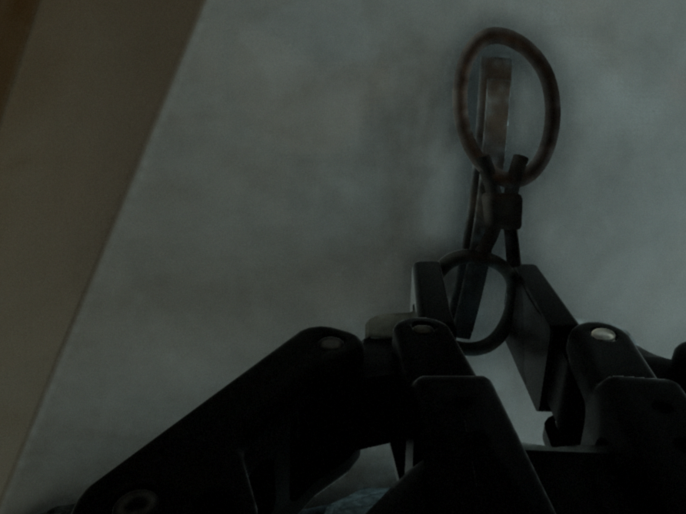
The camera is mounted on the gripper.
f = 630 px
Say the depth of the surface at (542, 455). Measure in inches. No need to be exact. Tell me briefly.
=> 4 inches, roughly.
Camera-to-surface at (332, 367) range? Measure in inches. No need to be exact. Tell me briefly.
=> About 4 inches.
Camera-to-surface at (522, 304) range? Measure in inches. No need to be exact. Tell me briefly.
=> 6 inches, roughly.
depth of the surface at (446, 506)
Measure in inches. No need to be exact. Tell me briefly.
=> Estimated at 3 inches.
